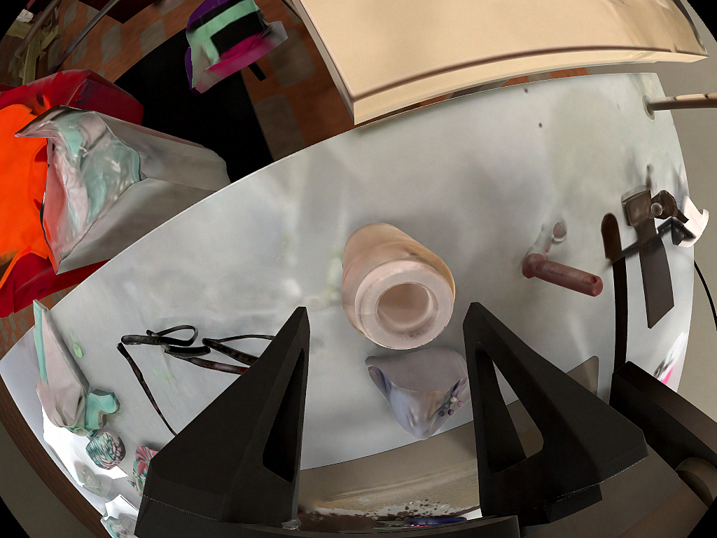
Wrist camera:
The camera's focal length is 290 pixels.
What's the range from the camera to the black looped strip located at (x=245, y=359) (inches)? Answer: About 6.2 inches
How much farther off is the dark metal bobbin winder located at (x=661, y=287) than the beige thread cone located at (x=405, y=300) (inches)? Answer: About 3.3 inches
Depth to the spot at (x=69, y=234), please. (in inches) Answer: About 9.4 inches
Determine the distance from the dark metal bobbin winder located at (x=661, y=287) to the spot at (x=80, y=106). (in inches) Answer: About 33.7 inches
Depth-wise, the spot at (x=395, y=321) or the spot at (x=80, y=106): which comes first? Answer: The spot at (x=395, y=321)
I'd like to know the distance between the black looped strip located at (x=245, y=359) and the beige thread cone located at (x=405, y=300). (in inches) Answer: About 4.1 inches
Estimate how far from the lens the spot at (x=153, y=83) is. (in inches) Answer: About 17.0 inches
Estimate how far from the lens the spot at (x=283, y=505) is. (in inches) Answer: About 2.5 inches
